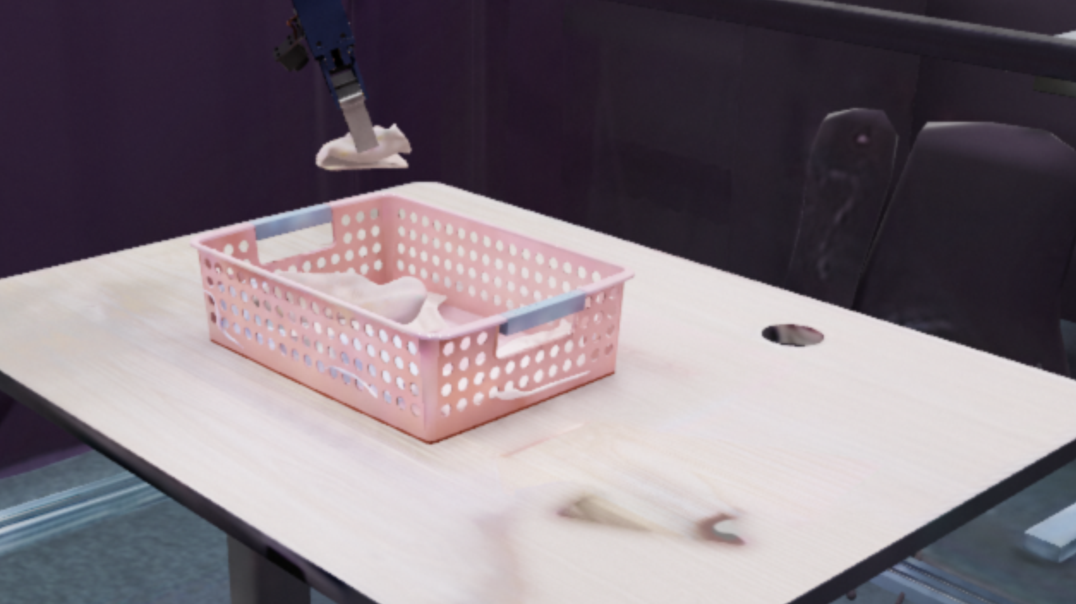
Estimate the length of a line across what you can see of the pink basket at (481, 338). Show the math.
True span ≈ 32.5 cm
Edge pixels: (197, 250), (602, 378)
Apparent span = √((602 − 197)² + (378 − 250)²) = 425 px
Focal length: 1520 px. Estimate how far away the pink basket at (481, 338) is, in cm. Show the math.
Distance = focal length × true span ÷ apparent span = 1520 × 32.5 ÷ 425 = 116.2 cm
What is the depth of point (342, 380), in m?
1.09
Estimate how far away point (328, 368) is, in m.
1.10
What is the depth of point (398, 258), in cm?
132.0
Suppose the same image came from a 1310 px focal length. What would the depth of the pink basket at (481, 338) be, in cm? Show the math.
Distance = focal length × true span ÷ apparent span = 1310 × 32.5 ÷ 425 = 100.2 cm
